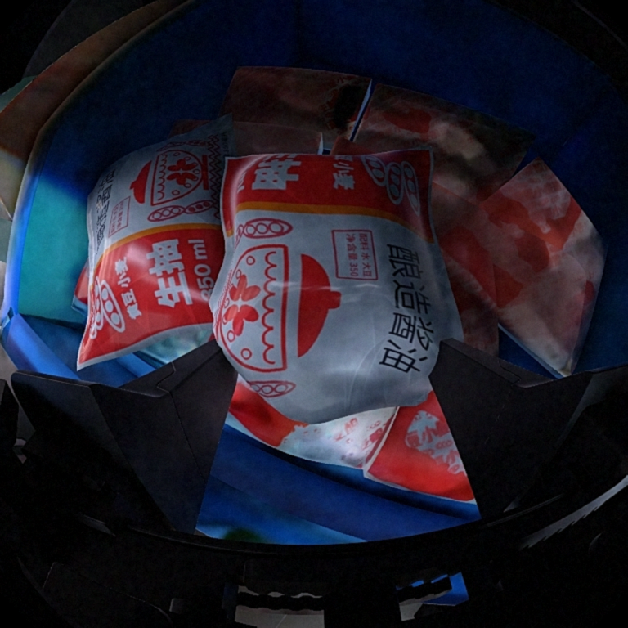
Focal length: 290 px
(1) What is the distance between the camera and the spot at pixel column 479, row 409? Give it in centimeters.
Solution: 7 cm
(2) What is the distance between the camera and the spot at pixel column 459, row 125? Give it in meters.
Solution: 0.16 m
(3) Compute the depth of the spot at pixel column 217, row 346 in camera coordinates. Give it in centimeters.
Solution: 9 cm
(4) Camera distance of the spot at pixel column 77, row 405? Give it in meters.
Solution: 0.04 m
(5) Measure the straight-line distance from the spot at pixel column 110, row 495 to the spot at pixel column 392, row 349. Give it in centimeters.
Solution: 9 cm
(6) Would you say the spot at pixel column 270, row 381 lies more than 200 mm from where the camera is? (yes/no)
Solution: No
